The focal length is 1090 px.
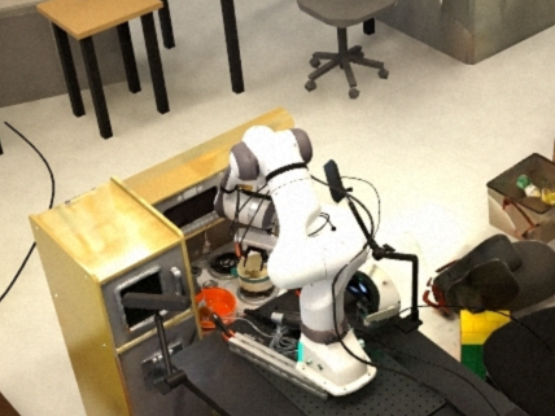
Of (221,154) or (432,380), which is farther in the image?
(221,154)

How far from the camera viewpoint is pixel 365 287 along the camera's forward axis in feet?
9.789

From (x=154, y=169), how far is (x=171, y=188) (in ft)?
0.403

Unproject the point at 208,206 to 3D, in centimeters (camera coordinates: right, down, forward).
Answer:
(-21.2, -0.4, 335.9)

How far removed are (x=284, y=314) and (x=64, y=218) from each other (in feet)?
2.250

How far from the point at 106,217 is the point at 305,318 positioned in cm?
70.3

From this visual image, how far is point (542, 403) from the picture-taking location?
121.73 inches

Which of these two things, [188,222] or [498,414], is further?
[188,222]

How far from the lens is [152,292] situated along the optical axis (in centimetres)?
304.5

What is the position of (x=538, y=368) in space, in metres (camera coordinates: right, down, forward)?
(0.771, 0.475, 3.189)

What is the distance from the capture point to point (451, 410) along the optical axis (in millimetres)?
2799

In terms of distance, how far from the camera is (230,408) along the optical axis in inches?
113.00

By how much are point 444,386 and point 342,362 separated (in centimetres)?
29.8

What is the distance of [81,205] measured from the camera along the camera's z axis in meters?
3.185

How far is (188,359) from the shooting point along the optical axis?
3029 mm

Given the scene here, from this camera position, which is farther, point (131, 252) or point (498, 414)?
point (131, 252)

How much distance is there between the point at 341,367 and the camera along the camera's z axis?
2.774 metres
